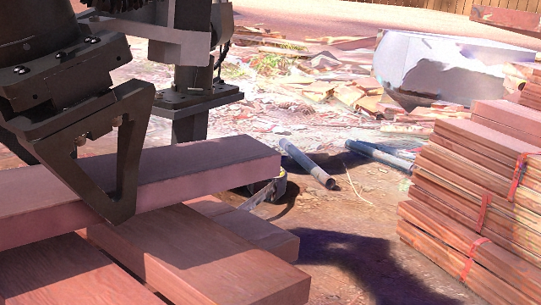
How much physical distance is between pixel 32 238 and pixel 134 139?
0.072 m

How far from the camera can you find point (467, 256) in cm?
73.0

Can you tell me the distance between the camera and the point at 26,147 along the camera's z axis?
267 millimetres

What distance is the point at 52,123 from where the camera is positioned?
10.26 inches

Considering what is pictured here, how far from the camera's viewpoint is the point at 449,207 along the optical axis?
2.550 feet

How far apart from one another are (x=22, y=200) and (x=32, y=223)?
0.017 m

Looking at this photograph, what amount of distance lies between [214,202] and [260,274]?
14.7cm

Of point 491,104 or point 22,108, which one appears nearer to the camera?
point 22,108

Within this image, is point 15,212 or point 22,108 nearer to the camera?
point 22,108

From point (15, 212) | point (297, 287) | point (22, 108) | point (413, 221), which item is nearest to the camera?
point (22, 108)

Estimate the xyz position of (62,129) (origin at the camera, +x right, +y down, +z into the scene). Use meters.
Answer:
(-0.096, -0.011, 0.265)

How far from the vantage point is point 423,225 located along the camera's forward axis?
0.790m

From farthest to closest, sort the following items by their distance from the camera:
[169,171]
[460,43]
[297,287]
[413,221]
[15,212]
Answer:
[460,43] → [413,221] → [169,171] → [297,287] → [15,212]

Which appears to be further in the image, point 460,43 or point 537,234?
point 460,43

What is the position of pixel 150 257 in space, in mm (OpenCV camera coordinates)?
(-70, 61, 333)

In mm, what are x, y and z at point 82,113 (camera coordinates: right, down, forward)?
(-89, -19, 269)

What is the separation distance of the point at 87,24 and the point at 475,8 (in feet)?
1.071

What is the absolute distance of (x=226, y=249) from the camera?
0.352 meters

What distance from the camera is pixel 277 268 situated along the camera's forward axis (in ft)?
1.098

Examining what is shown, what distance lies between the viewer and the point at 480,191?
72.9cm

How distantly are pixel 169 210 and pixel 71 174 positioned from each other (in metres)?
0.123

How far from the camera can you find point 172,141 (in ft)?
3.083

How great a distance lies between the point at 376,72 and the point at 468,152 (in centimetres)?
117.4
